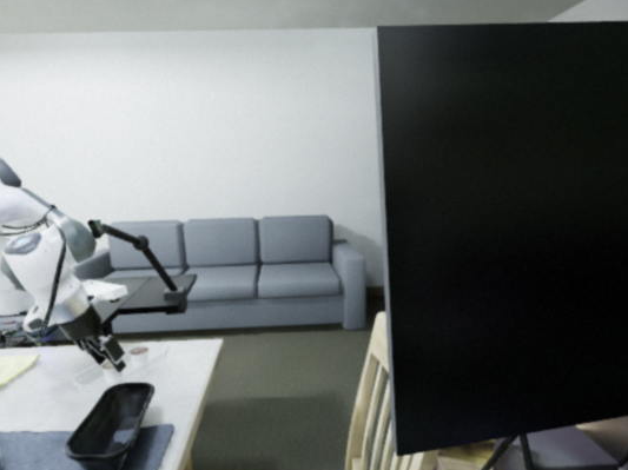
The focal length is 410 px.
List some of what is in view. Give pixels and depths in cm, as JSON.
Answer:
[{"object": "black tray", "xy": [94, 451], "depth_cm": 65.9}]

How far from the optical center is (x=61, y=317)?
2.653 ft

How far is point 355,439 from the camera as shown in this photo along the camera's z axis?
1009 millimetres

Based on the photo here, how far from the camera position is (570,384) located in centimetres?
53.9

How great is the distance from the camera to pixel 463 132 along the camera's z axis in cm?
48.3

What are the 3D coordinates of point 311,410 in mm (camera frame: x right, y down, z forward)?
(-14, 932, 2131)

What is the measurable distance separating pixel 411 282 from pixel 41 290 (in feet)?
2.294

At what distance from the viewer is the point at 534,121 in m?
0.487

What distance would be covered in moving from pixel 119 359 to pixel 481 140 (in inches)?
33.18

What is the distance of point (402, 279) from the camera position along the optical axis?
1.650 feet

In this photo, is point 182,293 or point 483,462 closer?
point 483,462

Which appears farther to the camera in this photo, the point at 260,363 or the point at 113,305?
the point at 260,363

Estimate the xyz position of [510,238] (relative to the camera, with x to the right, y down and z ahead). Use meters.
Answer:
(0.235, 0.006, 0.505)

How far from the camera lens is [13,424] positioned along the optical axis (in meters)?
0.786

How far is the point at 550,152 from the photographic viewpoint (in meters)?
0.494

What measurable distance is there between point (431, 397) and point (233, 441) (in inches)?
64.75

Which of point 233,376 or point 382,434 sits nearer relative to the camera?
point 382,434

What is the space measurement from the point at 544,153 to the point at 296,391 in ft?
6.941
